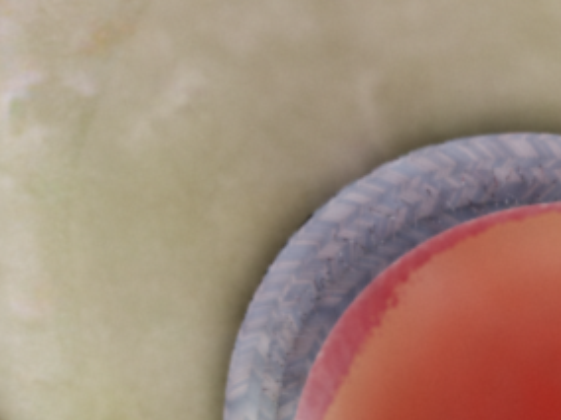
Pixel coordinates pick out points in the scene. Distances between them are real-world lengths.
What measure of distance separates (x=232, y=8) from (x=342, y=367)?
0.228 feet

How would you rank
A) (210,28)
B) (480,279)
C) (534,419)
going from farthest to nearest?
(210,28) → (480,279) → (534,419)

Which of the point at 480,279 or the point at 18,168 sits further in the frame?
the point at 18,168

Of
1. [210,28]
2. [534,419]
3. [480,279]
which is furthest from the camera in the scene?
[210,28]

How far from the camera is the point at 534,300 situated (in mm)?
81

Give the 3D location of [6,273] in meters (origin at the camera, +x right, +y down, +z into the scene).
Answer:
(-0.051, 0.012, 0.154)

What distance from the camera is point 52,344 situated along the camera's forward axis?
0.156m

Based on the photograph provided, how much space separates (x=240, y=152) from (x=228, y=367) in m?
0.040

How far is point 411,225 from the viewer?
143 mm

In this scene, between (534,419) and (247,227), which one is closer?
(534,419)

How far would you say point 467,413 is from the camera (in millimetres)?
67

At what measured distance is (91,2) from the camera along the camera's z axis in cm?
14.5

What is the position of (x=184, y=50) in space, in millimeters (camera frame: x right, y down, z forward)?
(-17, -28, 146)

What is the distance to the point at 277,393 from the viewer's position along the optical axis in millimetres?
149

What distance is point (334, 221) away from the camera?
0.143m

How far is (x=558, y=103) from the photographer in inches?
5.68

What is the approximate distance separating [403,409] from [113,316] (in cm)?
8.9

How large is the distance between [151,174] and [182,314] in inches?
1.05

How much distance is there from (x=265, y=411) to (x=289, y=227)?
0.033m

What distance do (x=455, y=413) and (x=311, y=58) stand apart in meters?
0.089

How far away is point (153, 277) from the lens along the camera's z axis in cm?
15.3

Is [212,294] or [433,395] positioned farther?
[212,294]

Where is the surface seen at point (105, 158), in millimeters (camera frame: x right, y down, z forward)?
(-32, -9, 150)
